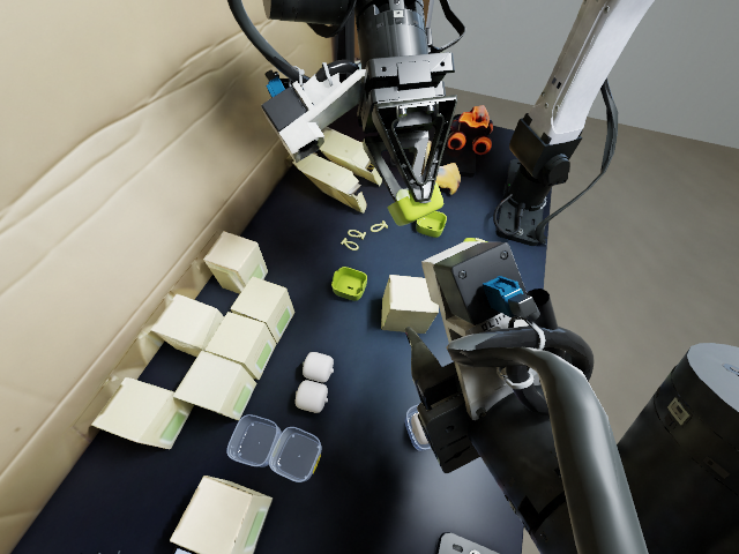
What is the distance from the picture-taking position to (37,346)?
1.014ft

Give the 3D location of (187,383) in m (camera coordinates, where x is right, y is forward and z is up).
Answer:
(-0.193, 0.361, -0.114)

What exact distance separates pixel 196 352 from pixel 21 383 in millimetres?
150

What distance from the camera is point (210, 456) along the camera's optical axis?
0.384 metres

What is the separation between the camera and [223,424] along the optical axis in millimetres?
403

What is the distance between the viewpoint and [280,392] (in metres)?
0.424

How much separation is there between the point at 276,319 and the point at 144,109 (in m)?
0.259

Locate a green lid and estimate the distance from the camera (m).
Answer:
(403, 207), 0.277 m

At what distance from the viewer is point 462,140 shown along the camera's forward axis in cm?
66.6

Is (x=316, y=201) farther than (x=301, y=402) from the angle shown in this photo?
Yes

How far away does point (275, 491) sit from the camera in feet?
1.208

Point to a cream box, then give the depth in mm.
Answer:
(230, 261), 447 mm

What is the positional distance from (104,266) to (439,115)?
13.86 inches

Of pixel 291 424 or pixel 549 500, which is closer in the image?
pixel 549 500

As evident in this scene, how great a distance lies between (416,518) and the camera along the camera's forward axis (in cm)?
35.9

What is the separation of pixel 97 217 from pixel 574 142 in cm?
58.7

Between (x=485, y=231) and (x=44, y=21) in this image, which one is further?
(x=485, y=231)

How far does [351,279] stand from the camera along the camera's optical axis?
0.514 meters

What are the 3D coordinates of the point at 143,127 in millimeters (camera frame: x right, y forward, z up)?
(-224, 338, 149)
